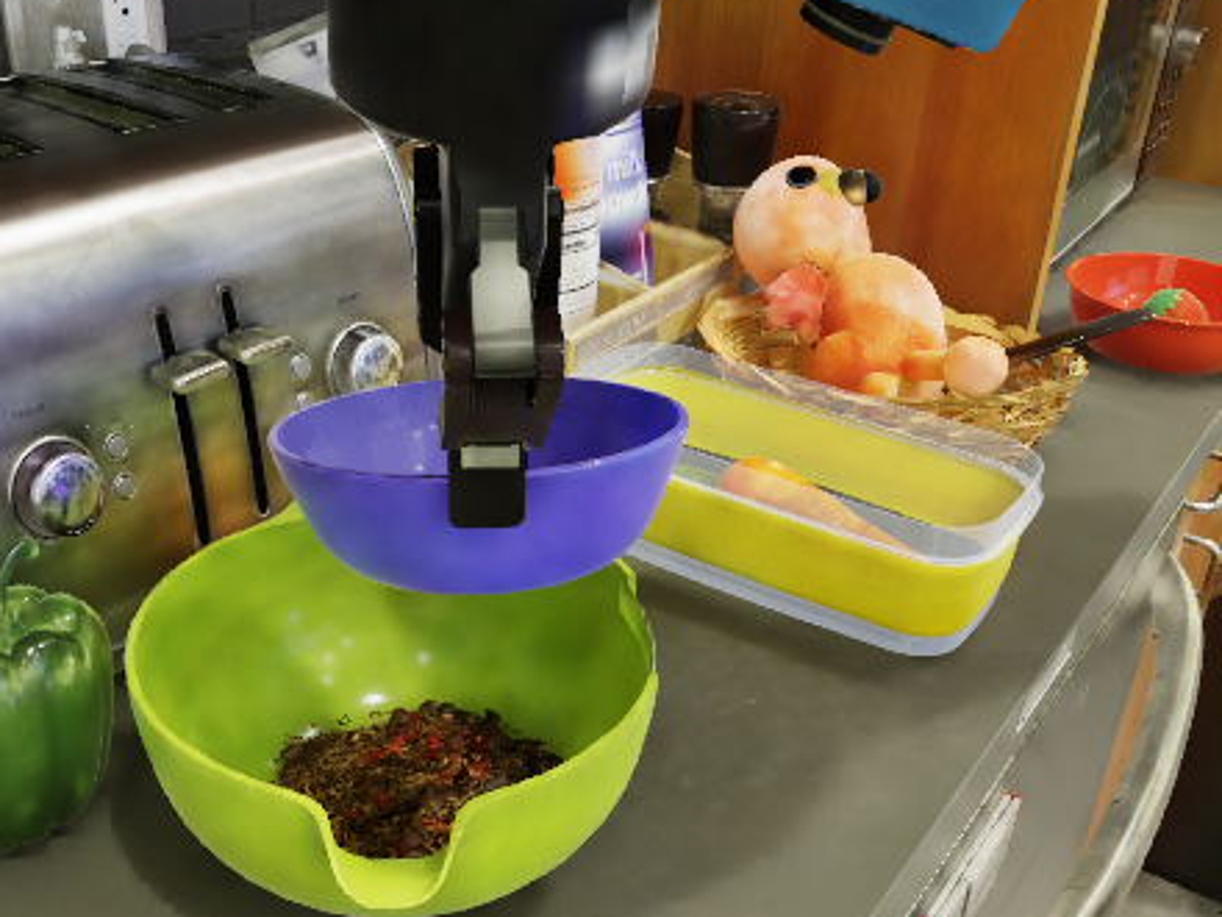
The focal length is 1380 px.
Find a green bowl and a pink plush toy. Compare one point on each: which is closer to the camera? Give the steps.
Green bowl: pixel (223, 615), depth ~ 54.4 cm
Pink plush toy: pixel (895, 340), depth ~ 77.0 cm
Depths: 54.4 < 77.0
Closer to the camera: green bowl
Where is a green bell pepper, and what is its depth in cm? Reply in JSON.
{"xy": [6, 687], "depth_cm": 47.5}
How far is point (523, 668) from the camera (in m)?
0.57
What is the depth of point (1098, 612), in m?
0.72
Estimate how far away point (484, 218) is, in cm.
30.7
